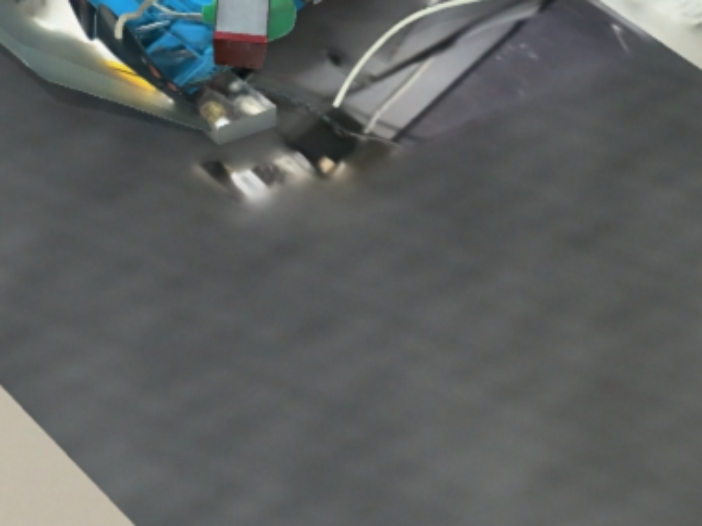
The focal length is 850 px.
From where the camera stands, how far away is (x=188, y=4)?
88.1 centimetres

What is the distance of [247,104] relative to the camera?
2.648 feet

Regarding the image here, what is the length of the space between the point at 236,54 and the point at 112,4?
21.3 cm

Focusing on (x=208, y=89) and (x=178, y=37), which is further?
(x=178, y=37)

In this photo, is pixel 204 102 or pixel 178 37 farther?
pixel 178 37

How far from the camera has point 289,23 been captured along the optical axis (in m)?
0.844

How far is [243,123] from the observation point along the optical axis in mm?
809

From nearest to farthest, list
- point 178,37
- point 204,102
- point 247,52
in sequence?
point 247,52
point 204,102
point 178,37

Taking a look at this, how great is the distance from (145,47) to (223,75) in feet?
0.314

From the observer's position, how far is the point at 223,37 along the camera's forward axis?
26.85 inches

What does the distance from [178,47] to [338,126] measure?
0.598 feet

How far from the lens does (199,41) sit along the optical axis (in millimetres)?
864

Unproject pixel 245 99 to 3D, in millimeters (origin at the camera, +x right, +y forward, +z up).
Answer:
(-100, 809, 156)

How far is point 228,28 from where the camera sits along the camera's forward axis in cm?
68.3

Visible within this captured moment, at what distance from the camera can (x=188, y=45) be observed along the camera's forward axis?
861 mm

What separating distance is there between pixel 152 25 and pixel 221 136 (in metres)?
0.146

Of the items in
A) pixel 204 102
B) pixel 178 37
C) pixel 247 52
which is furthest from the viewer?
pixel 178 37

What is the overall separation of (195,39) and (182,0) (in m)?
0.051

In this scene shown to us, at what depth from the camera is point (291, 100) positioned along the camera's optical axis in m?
0.840

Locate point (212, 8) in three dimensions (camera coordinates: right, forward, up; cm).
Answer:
(-13.6, 83.6, 25.0)

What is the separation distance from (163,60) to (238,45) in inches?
7.02

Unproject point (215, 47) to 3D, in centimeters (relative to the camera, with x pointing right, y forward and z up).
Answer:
(-11.2, 70.6, 17.9)
